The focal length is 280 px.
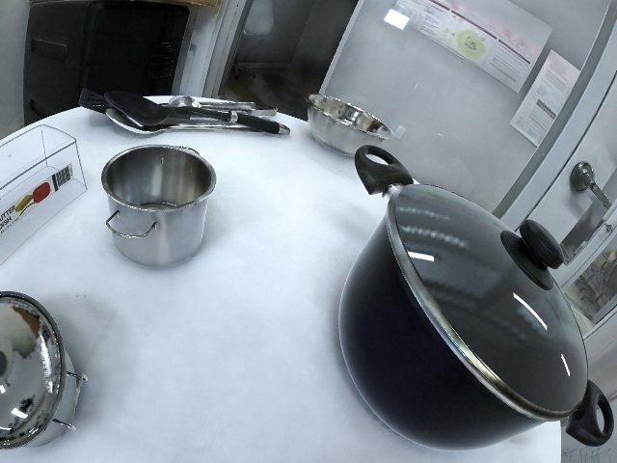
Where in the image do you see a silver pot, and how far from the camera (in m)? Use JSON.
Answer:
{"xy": [166, 186], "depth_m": 0.261}

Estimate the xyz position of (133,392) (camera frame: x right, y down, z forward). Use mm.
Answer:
(-113, 103, 138)

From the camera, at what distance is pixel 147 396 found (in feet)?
0.458

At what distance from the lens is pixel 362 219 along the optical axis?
1.289ft

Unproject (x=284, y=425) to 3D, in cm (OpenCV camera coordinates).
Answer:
(-1.6, 13.2, 16.1)

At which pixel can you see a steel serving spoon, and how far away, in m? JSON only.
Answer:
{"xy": [118, 115], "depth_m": 0.334}

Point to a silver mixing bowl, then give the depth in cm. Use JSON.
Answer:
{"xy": [341, 125], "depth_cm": 47.5}

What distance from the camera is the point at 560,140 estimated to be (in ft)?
1.679

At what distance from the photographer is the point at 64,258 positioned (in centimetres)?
17.7

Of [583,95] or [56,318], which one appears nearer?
[56,318]

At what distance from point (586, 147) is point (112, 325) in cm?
99.8

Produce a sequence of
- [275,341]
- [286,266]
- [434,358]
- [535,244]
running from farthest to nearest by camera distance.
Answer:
[286,266] → [275,341] → [535,244] → [434,358]

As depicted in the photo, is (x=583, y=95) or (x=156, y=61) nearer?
(x=583, y=95)

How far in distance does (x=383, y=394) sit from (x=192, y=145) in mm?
388

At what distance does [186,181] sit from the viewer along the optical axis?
257 millimetres

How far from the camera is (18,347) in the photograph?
86mm

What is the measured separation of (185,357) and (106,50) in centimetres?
73.0

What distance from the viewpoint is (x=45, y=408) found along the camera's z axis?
0.079 m

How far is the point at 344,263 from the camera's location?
1.012 ft

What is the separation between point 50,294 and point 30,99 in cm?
100.5
